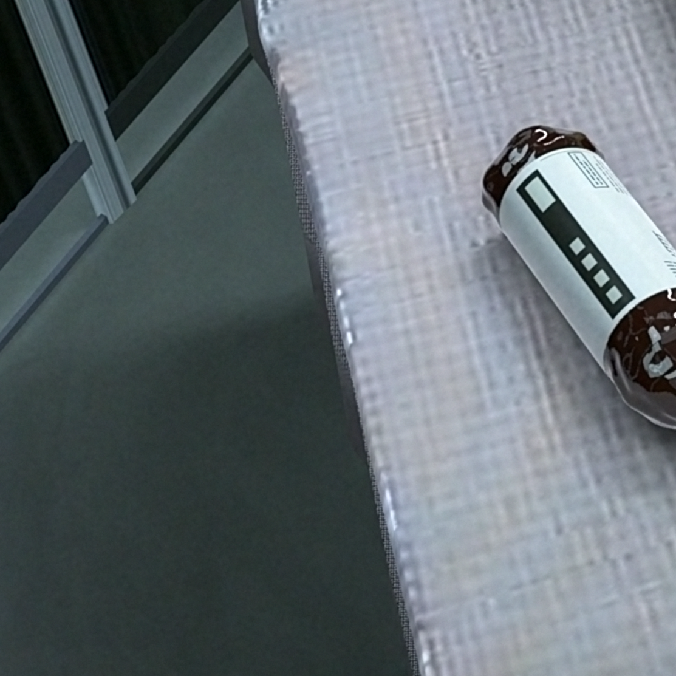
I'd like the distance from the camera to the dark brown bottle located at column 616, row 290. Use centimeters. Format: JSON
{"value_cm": 102.8}

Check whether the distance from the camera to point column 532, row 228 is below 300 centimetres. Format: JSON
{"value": true}

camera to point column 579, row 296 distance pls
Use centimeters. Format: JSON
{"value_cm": 104.4}

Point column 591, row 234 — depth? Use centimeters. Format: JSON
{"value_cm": 105.2}

